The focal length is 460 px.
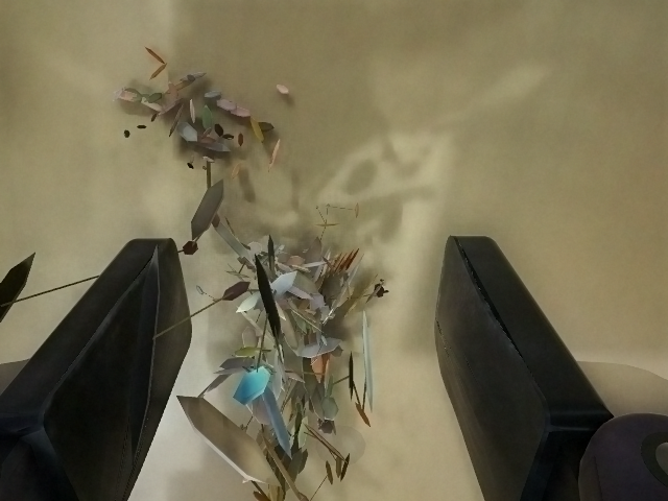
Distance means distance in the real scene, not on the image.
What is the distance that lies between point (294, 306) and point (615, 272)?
6.7 cm

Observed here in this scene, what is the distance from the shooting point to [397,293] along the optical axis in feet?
0.321

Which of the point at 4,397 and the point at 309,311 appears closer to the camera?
the point at 4,397

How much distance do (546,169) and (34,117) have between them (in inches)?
3.88

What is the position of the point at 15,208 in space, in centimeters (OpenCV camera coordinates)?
(-6.4, -0.8, 9.2)

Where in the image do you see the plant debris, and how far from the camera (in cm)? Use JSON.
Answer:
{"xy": [189, 137], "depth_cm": 8.4}

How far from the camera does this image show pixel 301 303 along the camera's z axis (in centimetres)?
9.1

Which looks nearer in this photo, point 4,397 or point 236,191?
point 4,397

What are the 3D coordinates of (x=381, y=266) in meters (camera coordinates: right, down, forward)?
(0.010, 0.003, 0.096)

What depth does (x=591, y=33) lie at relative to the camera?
0.272ft

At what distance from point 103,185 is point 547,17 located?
0.089 m

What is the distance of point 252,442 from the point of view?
0.064 m

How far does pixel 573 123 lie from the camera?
8.8 cm

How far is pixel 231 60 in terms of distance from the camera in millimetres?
84

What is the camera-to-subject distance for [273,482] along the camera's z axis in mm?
61

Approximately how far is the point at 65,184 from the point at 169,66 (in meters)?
0.031

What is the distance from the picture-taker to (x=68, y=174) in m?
0.090
